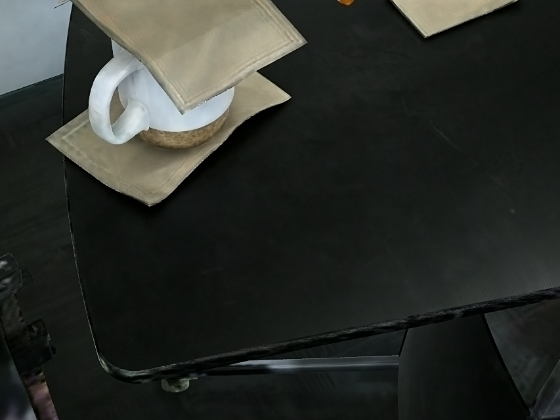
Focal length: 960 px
How far into the scene is pixel 476,126, counting from the camera?
about 29.8 inches
Depth check: which is nearer the camera, pixel 197,411 or pixel 453,286?
pixel 453,286
Can you tell how far pixel 409,197 is from the camera?
about 28.0 inches
Distance between pixel 409,197 and pixel 476,126 please
about 3.7 inches
i need the depth for pixel 164,223
about 27.1 inches
From where this photo was taken, how far away is pixel 311,189?
about 28.1 inches
How far is pixel 145,334 from me, looking through this camera?
about 25.0 inches
Let me check the distance from pixel 145,334 to pixel 453,286.
about 8.5 inches
